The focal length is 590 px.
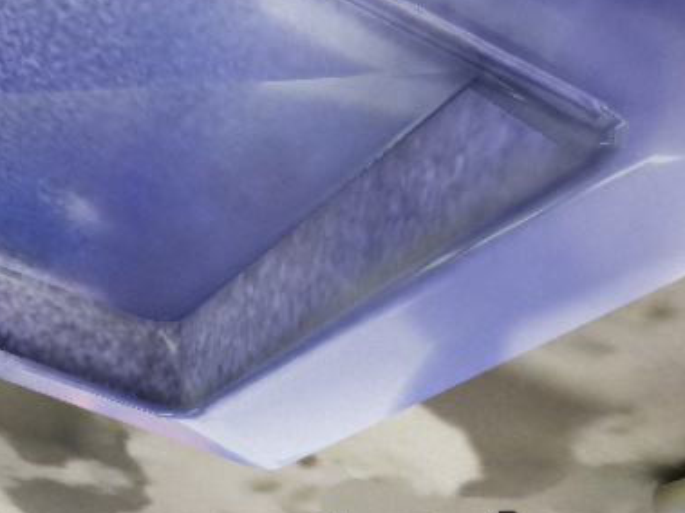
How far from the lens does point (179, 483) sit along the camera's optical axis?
8.48 inches

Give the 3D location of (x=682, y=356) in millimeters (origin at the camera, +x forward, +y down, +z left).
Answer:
(126, 23, -77)

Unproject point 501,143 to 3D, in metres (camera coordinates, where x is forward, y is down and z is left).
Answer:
(0.083, -0.017, -0.024)

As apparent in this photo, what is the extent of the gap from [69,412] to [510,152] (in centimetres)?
17.3

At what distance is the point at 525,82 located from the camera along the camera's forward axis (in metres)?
0.079

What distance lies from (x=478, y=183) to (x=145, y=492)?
19.3 cm

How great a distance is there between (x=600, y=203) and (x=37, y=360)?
0.395ft

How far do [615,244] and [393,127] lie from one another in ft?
0.129

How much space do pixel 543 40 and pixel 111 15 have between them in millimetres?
67

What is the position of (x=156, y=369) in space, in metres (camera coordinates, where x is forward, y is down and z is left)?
(0.138, 0.025, 0.041)

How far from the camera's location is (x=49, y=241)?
5.19 inches

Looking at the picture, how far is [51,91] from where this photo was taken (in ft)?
0.349

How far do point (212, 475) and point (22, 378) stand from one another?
8.6cm

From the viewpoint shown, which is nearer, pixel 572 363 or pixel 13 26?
pixel 13 26

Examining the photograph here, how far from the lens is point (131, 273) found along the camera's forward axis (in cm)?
13.3

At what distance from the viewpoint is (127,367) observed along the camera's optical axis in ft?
0.453

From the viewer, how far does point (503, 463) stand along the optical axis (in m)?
0.167

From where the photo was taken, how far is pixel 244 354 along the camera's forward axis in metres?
0.123

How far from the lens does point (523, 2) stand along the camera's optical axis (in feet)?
0.211
